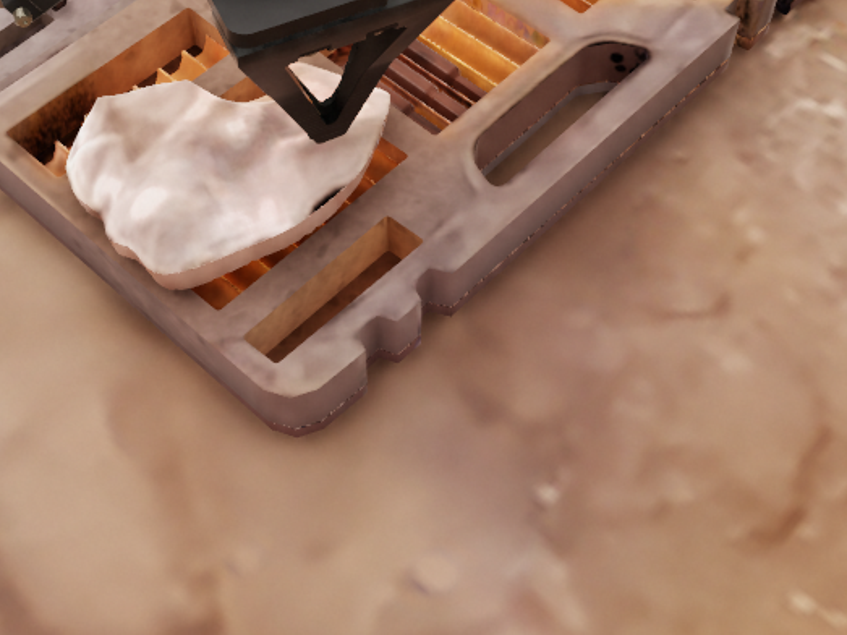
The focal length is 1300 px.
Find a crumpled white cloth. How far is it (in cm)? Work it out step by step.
Location: (191, 219)
Endpoints: (68, 180), (352, 192)
Size in pixels = √((352 − 68)² + (192 − 180)²) = 284 px
Physical size ≈ 10.6 cm
Distance from the camera = focal length × physical size ÷ size in pixels = 1300 × 10.6 ÷ 284 = 48.5 cm
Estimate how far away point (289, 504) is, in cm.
44.6
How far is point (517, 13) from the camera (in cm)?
54.4
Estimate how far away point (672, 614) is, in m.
0.421
